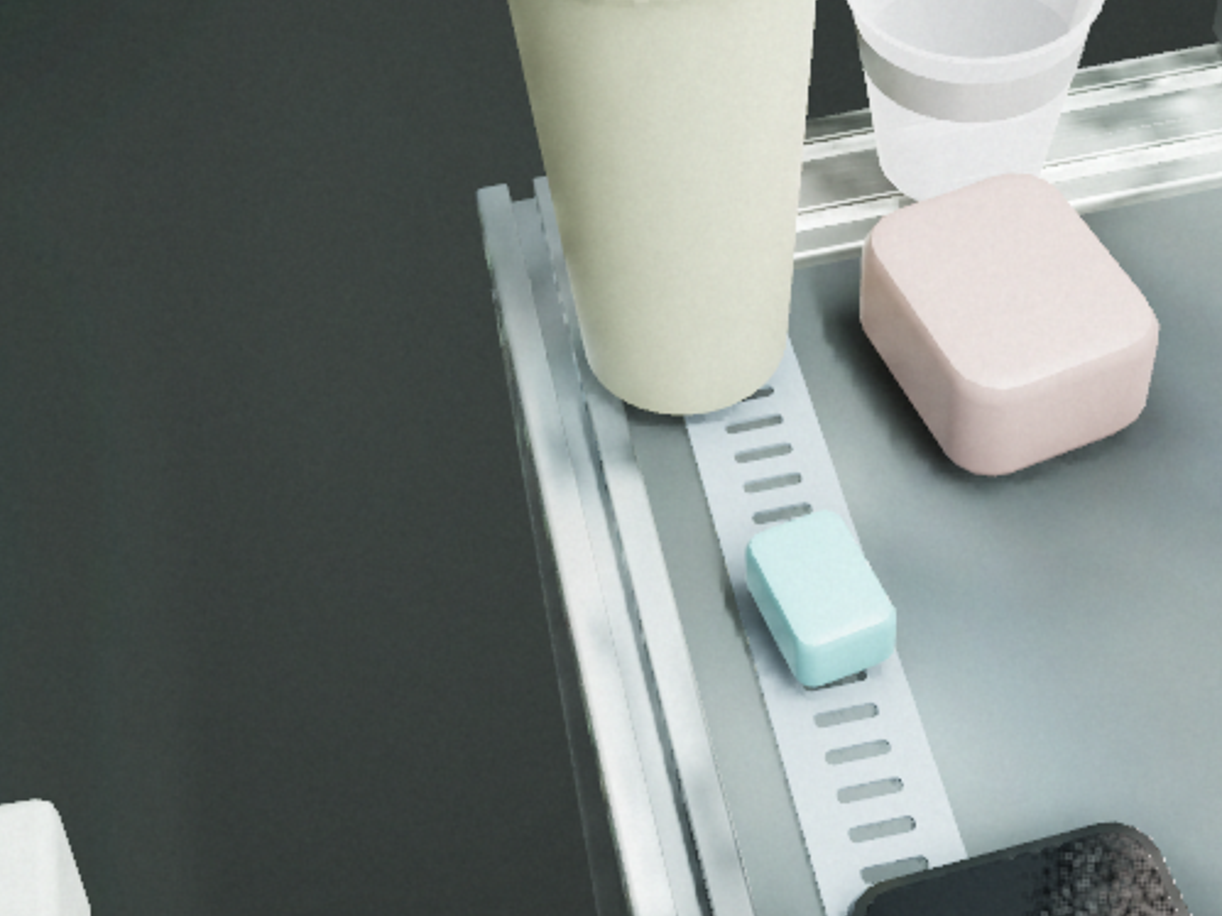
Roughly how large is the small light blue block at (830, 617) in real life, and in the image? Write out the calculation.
Physical span ≈ 4.2 cm
Opposite edges: (782, 524), (858, 670)
Span in pixels = √((858 − 782)² + (670 − 524)²) = 165 px
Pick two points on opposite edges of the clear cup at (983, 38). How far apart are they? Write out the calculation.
Physical span ≈ 6.9 cm
Opposite edges: (862, 64), (1096, 16)
Span in pixels = √((1096 − 862)² + (64 − 16)²) = 239 px
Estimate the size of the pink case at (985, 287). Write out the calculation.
Physical span ≈ 8.2 cm
Opposite edges: (926, 198), (1089, 443)
Span in pixels = √((1089 − 926)² + (443 − 198)²) = 294 px
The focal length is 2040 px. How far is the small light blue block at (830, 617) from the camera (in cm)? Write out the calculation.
Depth = focal length × physical span ÷ span in pixels = 2040 × 4.2 ÷ 165 = 51.9 cm
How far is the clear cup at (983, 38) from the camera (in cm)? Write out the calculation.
Depth = focal length × physical span ÷ span in pixels = 2040 × 6.9 ÷ 239 = 58.9 cm
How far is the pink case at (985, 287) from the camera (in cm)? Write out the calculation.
Depth = focal length × physical span ÷ span in pixels = 2040 × 8.2 ÷ 294 = 56.9 cm
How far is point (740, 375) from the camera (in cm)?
57.7
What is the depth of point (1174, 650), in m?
0.532
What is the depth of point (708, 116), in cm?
48.9
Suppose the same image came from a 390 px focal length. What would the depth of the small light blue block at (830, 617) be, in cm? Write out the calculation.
Depth = focal length × physical span ÷ span in pixels = 390 × 4.2 ÷ 165 = 9.9 cm
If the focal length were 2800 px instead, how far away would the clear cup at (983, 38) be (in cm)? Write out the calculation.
Depth = focal length × physical span ÷ span in pixels = 2800 × 6.9 ÷ 239 = 80.8 cm
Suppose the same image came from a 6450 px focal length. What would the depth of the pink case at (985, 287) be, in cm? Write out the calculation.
Depth = focal length × physical span ÷ span in pixels = 6450 × 8.2 ÷ 294 = 179.9 cm
